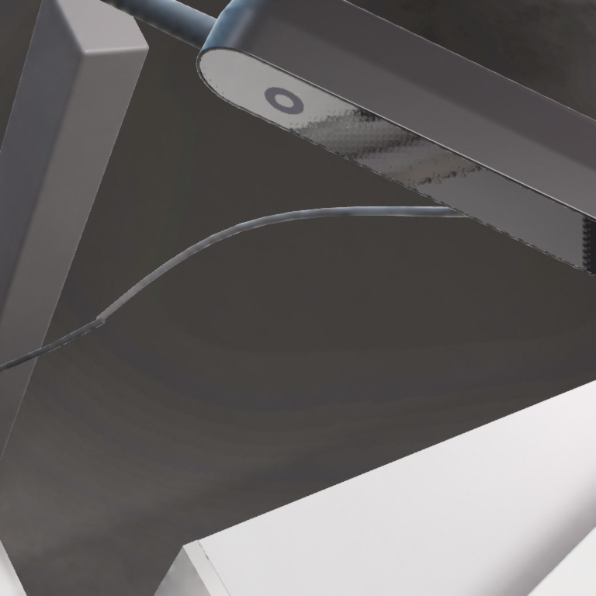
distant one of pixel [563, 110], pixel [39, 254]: pixel [39, 254]
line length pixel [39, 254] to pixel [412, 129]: 89.1 centimetres
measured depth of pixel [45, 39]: 112.0 centimetres
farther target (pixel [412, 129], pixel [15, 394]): pixel [15, 394]
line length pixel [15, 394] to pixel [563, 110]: 108.9 centimetres
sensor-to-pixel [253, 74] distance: 40.6 centimetres
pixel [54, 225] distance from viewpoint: 122.7 centimetres
